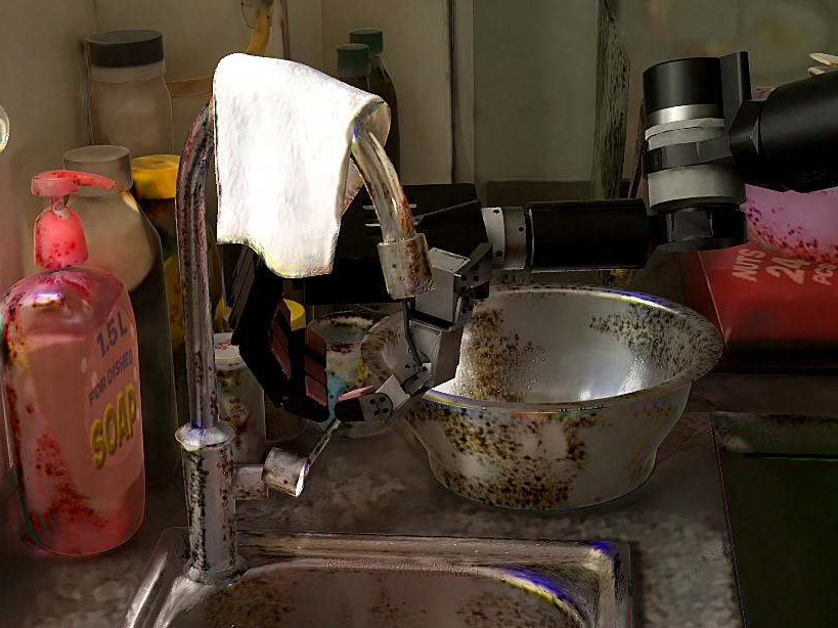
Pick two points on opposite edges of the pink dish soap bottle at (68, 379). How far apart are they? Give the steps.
True span ≈ 28.5 cm
Edge pixels: (53, 169), (82, 554)
Span in pixels = √((82 - 53)² + (554 - 169)²) = 386 px
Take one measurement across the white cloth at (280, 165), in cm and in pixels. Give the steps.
True span ≈ 9.9 cm
Edge pixels: (213, 137), (354, 196)
Span in pixels = √((354 - 213)² + (196 - 137)²) = 153 px
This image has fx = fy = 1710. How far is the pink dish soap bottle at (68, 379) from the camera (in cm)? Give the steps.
Distance = focal length · true span / span in pixels = 1710 · 28.5 / 386 = 126.3 cm
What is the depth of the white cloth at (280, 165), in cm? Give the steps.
Distance = focal length · true span / span in pixels = 1710 · 9.9 / 153 = 110.6 cm
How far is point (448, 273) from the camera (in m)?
1.150
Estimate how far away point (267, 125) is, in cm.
105.4
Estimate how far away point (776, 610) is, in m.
1.545
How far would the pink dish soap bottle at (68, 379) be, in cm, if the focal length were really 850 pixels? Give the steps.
Distance = focal length · true span / span in pixels = 850 · 28.5 / 386 = 62.8 cm
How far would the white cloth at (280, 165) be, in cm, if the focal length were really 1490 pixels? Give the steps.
Distance = focal length · true span / span in pixels = 1490 · 9.9 / 153 = 96.4 cm
